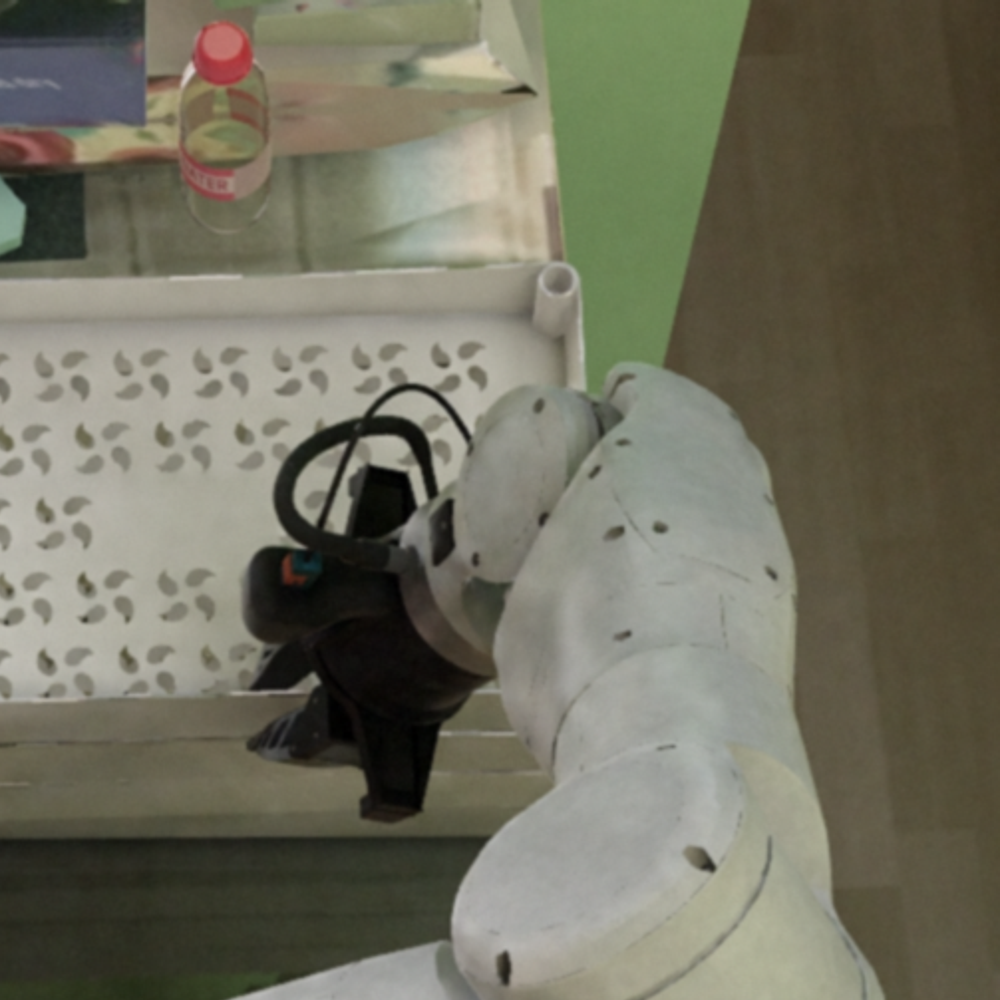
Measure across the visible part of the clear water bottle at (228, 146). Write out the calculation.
Real size ≈ 4.1 cm
Edges: (179, 148), (270, 145)
Size in pixels = √((270 − 179)² + (148 − 145)²) = 91 px
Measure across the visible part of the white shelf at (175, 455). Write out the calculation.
Real size ≈ 20.8 cm
Edges: (171, 276), (182, 737)
Size in pixels = √((182 − 171)² + (737 − 276)²) = 461 px
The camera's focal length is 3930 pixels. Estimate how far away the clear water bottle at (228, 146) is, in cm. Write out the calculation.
Depth = focal length × real size / size in pixels = 3930 × 4.1 / 91 = 177.1 cm
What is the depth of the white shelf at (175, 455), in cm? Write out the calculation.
Depth = focal length × real size / size in pixels = 3930 × 20.8 / 461 = 177.3 cm
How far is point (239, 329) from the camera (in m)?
1.76
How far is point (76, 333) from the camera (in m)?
1.76
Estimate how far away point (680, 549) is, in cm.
131.1
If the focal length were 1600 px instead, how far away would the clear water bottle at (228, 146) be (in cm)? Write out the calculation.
Depth = focal length × real size / size in pixels = 1600 × 4.1 / 91 = 72.1 cm
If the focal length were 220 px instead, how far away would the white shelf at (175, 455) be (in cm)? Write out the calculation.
Depth = focal length × real size / size in pixels = 220 × 20.8 / 461 = 9.9 cm
